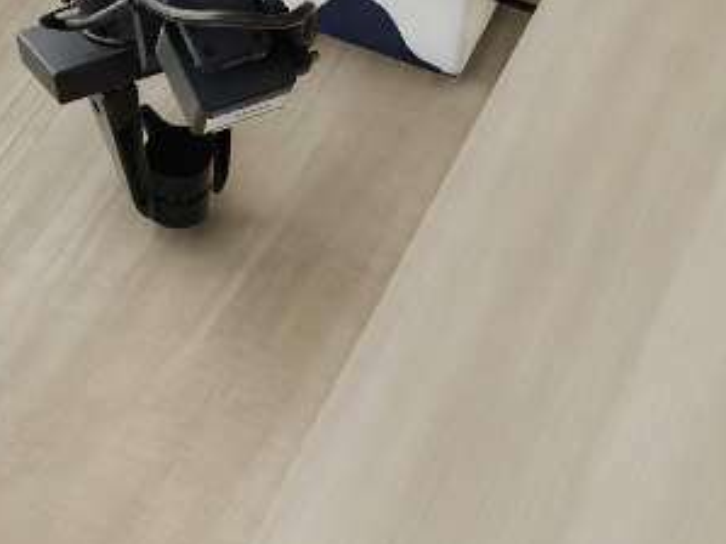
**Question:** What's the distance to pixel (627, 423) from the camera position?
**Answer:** 555 millimetres

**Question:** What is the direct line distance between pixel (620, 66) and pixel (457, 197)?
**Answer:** 76 millimetres

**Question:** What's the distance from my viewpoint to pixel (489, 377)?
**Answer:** 562 millimetres

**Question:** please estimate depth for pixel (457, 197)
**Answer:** 600 millimetres

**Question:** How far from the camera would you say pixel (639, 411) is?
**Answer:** 558 millimetres

